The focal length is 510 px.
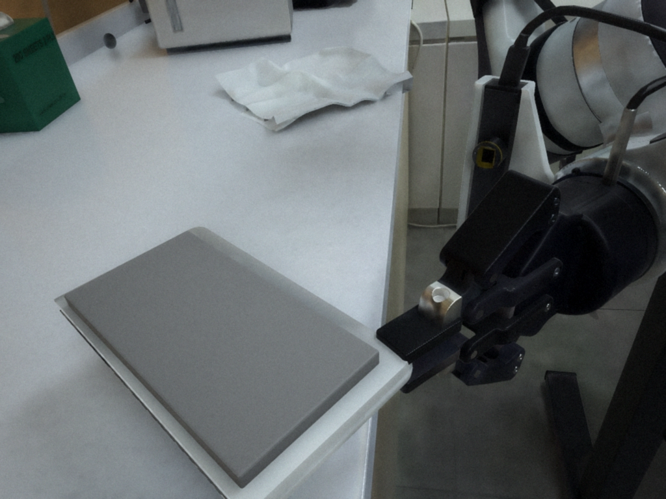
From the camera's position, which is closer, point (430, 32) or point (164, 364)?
point (164, 364)

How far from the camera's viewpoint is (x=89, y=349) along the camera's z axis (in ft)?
1.11

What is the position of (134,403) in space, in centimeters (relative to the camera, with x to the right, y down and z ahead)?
(-11.7, 9.1, 29.8)

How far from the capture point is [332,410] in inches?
8.06

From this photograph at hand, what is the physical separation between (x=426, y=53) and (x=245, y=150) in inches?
43.58

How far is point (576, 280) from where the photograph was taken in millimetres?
286

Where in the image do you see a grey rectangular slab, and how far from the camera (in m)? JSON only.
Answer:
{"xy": [259, 403], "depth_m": 0.201}

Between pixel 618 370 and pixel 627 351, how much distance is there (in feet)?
0.26

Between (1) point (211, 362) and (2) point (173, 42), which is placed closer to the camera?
(1) point (211, 362)

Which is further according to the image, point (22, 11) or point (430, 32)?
point (430, 32)

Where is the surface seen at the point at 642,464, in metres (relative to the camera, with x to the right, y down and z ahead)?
(0.505, 0.352, 0.827)

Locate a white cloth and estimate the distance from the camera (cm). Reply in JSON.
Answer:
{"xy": [361, 80], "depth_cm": 69.3}

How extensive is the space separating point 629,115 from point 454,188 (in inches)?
59.69

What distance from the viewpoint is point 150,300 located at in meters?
0.26

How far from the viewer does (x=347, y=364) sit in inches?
8.40

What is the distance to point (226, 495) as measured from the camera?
18.3 cm

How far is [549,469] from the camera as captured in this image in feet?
3.66

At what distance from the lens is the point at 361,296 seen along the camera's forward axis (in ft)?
1.16

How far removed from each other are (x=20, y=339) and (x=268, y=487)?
0.26 m
